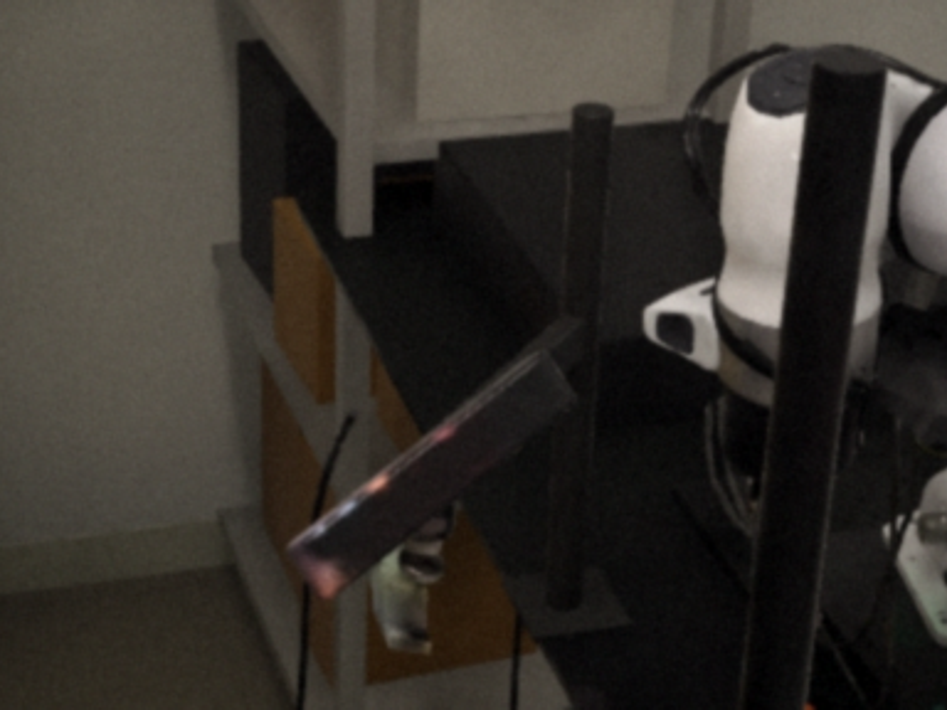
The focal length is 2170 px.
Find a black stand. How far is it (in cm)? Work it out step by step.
Pixel: (815, 316)
Edge pixels: (774, 377), (845, 385)
Size in the image = √((845 - 774)² + (385 - 377)²) = 71 px
True size ≈ 2.7 cm
Distance from the camera = focal length · true size / size in the image = 2170 · 2.7 / 71 = 82.5 cm
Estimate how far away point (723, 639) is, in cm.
155.9
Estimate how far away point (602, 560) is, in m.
1.648
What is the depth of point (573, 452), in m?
1.514
